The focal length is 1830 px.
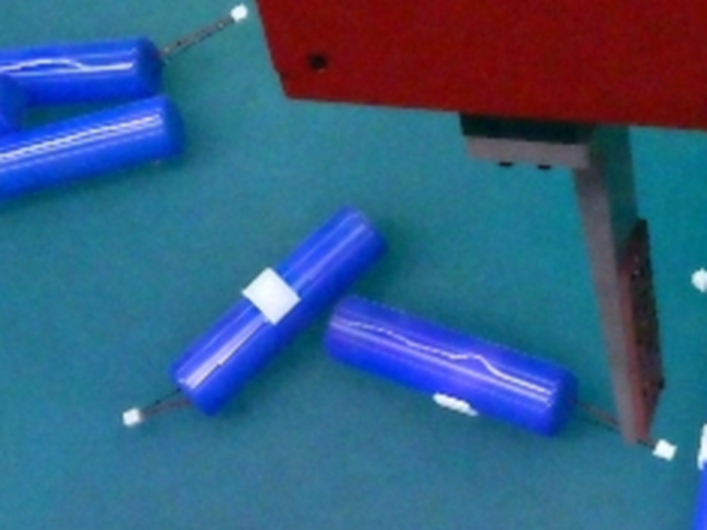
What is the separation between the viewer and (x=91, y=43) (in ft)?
1.797

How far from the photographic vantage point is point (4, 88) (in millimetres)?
542

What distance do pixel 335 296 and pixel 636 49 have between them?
0.188m

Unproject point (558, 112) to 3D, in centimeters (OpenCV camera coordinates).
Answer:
(3.9, -2.9, 34.3)

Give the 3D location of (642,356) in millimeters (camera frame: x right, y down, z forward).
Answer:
(64, 21, 405)

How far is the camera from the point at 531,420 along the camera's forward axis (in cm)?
46.2

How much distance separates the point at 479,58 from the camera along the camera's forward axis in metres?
0.340

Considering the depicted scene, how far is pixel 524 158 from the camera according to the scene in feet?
1.173

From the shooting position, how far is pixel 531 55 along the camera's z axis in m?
0.335

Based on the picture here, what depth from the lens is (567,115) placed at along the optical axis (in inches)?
13.49

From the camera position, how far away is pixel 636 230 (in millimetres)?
395

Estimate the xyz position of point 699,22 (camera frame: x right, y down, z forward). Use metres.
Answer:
(0.061, -0.043, 0.317)

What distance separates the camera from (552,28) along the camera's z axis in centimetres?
32.9
